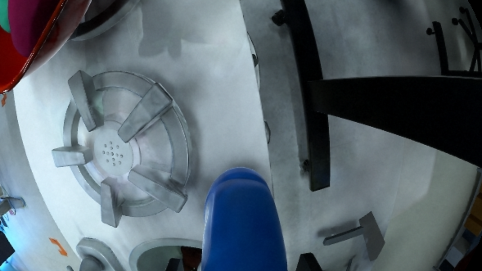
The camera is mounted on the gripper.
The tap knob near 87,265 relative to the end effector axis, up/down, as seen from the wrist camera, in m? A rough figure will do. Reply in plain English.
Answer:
In the gripper's frame, the tap knob near 87,265 sits relative to its pointing line, up or down, at 0.09 m down.
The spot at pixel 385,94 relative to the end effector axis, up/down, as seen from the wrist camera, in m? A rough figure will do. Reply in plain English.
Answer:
In the gripper's frame, the spot at pixel 385,94 sits relative to its pointing line, up or down, at 0.12 m up.
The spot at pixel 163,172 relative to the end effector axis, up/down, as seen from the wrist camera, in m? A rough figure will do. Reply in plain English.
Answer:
In the gripper's frame, the spot at pixel 163,172 sits relative to its pointing line, up or down, at 0.04 m up.
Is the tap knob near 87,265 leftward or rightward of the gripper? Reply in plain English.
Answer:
To line up with the tap knob near 87,265, the gripper must shift left.
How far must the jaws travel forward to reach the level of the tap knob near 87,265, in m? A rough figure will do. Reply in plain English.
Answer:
Only counting the approach direction, the tap knob near 87,265 is forward of the fingertip plane by 0.04 m.
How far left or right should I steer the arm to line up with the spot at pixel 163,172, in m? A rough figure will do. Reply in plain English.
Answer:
The sideways correction needed to align the end effector with the spot at pixel 163,172 is 0.06 m to the left.
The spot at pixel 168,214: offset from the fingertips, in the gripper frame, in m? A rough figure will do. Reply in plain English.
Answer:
Measured from the fingertips in the gripper's own frame, the spot at pixel 168,214 lies 0.06 m to the left, 0.01 m down and 0.07 m forward.
